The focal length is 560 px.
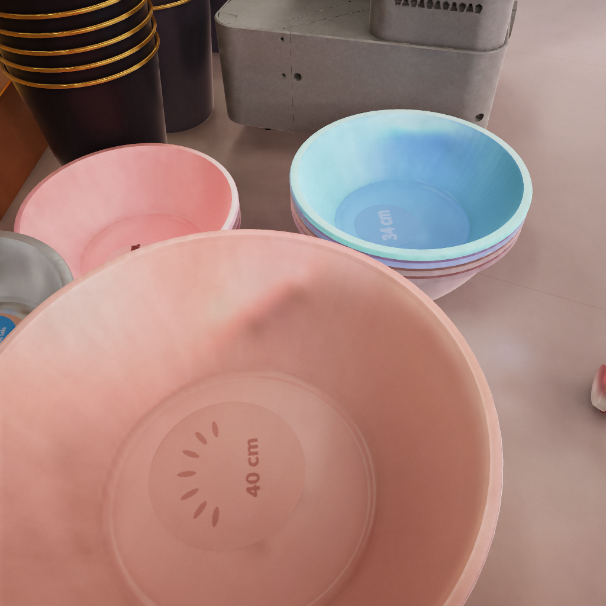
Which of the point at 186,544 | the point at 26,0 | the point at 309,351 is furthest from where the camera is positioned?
the point at 26,0

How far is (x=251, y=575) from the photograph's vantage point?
1.511ft

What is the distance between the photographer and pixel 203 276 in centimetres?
55.1

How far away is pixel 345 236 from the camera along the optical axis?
724mm

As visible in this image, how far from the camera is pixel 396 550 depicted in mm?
437

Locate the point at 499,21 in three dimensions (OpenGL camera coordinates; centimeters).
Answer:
(29.7, 42.4, -85.2)

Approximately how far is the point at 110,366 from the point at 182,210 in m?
0.447

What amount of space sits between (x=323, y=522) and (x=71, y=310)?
11.30 inches

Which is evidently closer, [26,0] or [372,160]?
[26,0]

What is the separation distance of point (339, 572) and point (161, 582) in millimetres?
145

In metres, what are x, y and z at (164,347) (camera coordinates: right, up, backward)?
(-0.138, -0.044, -0.562)

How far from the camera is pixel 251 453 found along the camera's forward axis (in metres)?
0.530

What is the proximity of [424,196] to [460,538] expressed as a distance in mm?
651

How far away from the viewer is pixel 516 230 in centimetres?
75.0

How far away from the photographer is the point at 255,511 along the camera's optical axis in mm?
494

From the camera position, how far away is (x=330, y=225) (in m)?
0.739

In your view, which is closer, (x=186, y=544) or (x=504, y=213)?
(x=186, y=544)
